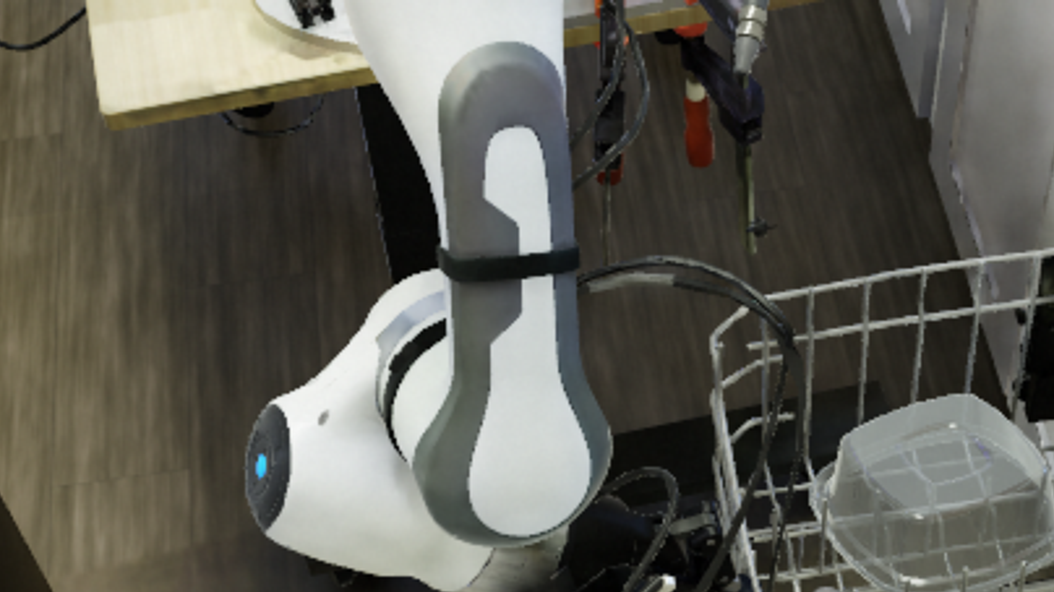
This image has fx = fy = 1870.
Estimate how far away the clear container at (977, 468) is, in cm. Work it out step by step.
Actual span ≈ 15.6 cm
Opposite edges: (848, 561), (1032, 445)
Span in pixels = sqrt((1032 - 848)^2 + (561 - 445)^2) = 218 px
Distance = focal length * actual span / span in pixels = 1870 * 15.6 / 218 = 133.8 cm
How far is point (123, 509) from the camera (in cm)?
206.3
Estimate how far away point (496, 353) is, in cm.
90.2
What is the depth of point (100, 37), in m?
1.347
